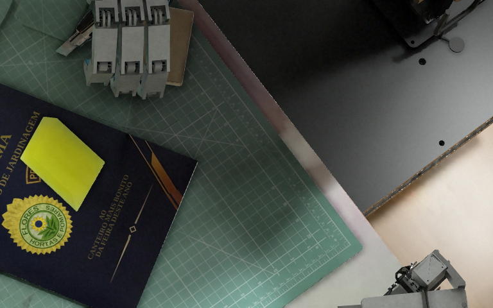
How long is the yellow card @ (79,171) in m? 0.1
Along the viewing direction, how far away is the yellow card @ (79,171) in m? 1.5
How far away from the viewer does the navy diploma @ (110,217) sit in m? 1.5
